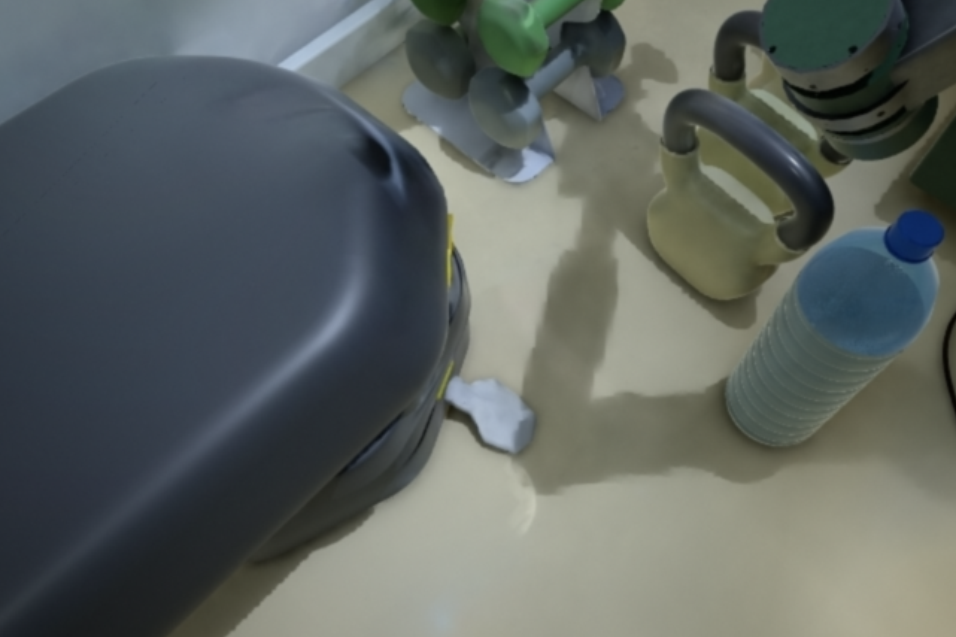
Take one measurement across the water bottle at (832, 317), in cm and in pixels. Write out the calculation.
True size ≈ 9.4 cm
Edges: (795, 280), (882, 368)
Size in the image = √((882 − 795)² + (368 − 280)²) = 124 px
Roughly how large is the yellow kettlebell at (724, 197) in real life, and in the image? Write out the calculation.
True size ≈ 17.6 cm
Edges: (662, 135), (788, 262)
Size in the image = √((788 − 662)² + (262 − 135)²) = 179 px
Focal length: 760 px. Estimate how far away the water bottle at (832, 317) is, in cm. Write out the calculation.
Depth = focal length × true size / size in the image = 760 × 9.4 / 124 = 57.6 cm
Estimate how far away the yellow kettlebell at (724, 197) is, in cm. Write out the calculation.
Depth = focal length × true size / size in the image = 760 × 17.6 / 179 = 74.7 cm
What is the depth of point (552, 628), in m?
0.672
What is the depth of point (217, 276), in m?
0.538
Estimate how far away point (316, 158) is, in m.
0.591
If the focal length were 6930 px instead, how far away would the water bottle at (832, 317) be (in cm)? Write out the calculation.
Depth = focal length × true size / size in the image = 6930 × 9.4 / 124 = 525.3 cm
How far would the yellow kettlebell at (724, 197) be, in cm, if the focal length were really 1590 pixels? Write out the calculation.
Depth = focal length × true size / size in the image = 1590 × 17.6 / 179 = 156.3 cm
